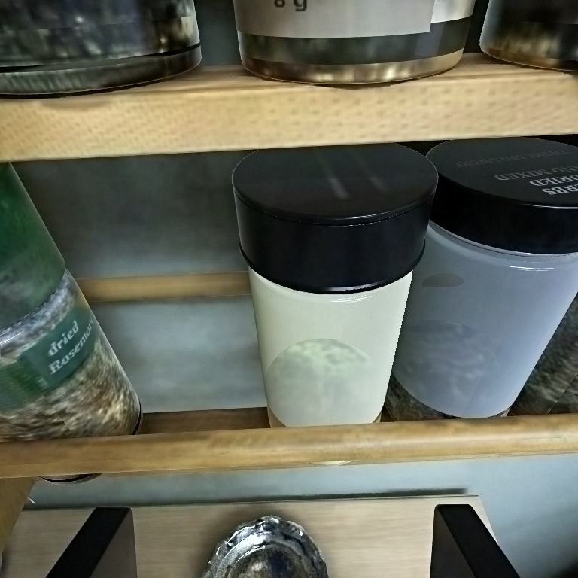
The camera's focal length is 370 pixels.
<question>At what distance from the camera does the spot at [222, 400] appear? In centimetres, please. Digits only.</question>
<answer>23.5</answer>
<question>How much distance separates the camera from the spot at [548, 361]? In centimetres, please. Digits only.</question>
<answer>13.2</answer>
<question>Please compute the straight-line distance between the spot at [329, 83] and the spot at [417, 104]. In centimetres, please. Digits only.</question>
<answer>1.6</answer>
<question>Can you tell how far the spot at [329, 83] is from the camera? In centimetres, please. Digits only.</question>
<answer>6.4</answer>
